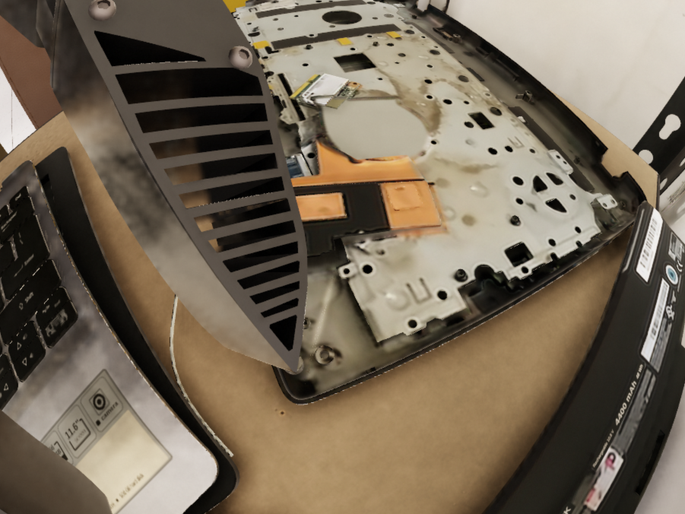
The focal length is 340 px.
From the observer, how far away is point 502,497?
0.06 meters

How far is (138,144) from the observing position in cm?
3.2

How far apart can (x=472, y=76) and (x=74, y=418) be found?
9.82 inches

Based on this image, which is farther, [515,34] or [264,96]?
[515,34]

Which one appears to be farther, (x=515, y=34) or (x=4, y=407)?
(x=515, y=34)

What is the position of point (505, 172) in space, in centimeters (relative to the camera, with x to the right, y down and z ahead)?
(7.3, -3.8, 13.5)

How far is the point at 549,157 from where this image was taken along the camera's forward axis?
0.14 metres

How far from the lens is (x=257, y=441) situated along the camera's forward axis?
0.09 meters

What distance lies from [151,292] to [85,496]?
8.6 centimetres

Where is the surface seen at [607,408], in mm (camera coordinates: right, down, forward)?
(83, 48, 75)

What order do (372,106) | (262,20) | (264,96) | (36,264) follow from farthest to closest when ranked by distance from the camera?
(262,20)
(372,106)
(36,264)
(264,96)

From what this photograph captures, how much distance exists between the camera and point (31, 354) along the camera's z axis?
0.269 feet

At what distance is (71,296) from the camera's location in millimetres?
95

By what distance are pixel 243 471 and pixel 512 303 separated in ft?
0.33

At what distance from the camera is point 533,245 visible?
0.12 m

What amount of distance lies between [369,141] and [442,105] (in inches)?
2.02

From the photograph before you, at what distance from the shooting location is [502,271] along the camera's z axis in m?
0.11
